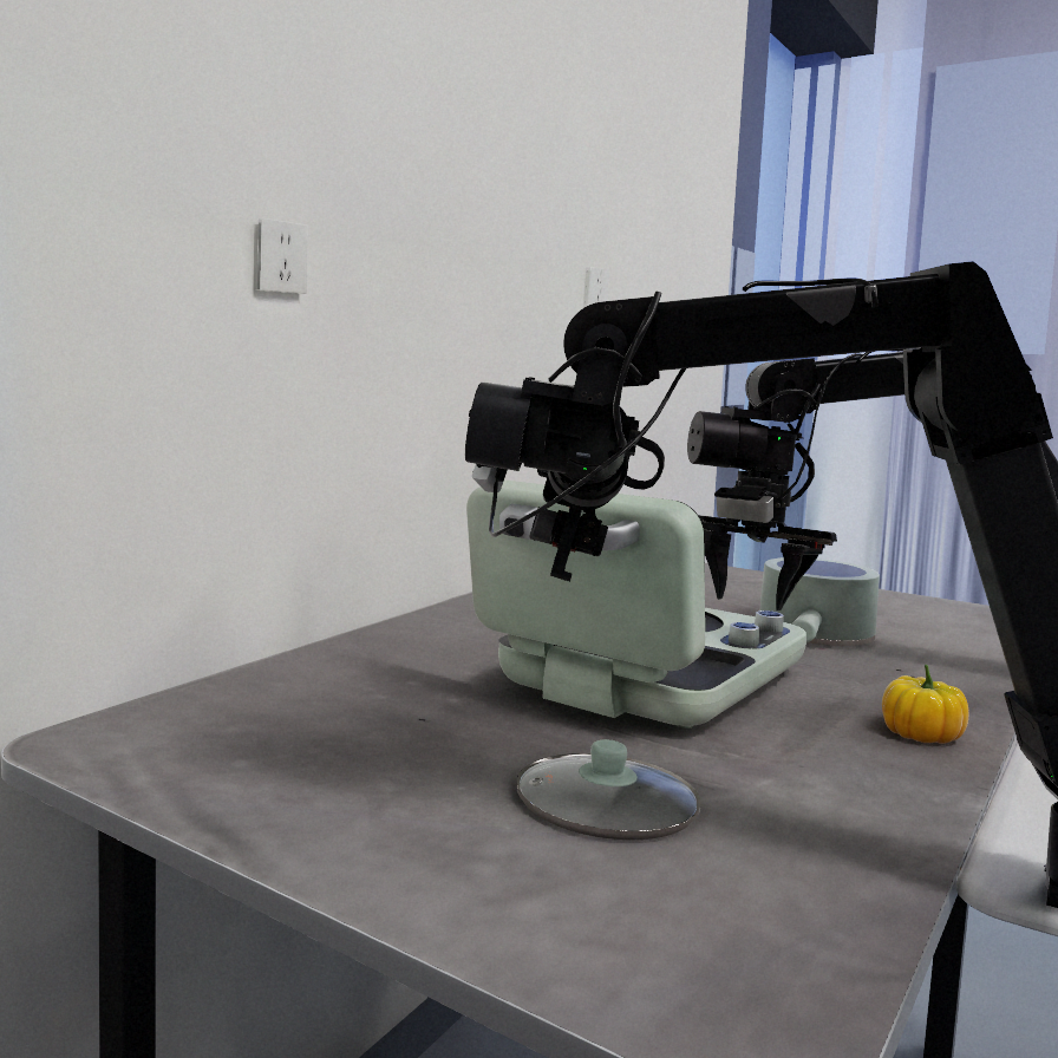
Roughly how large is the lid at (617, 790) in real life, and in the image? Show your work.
Physical size ≈ 15.6 cm
Edge pixels: (520, 771), (700, 807)
Size in pixels = √((700 − 520)² + (807 − 771)²) = 184 px
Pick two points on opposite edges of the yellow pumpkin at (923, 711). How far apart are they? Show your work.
Physical size ≈ 7.3 cm
Edge pixels: (904, 737), (945, 683)
Size in pixels = √((945 − 904)² + (737 − 683)²) = 68 px
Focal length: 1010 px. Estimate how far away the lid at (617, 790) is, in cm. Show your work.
Depth = focal length × physical size / size in pixels = 1010 × 15.6 / 184 = 85.6 cm
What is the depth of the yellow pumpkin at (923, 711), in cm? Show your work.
Depth = focal length × physical size / size in pixels = 1010 × 7.3 / 68 = 108.4 cm
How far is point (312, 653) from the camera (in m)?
1.284
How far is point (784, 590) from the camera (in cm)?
115.1
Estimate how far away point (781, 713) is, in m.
1.113
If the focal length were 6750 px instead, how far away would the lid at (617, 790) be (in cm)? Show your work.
Depth = focal length × physical size / size in pixels = 6750 × 15.6 / 184 = 572.3 cm
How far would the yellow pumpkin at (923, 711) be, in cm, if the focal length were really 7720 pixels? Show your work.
Depth = focal length × physical size / size in pixels = 7720 × 7.3 / 68 = 828.8 cm
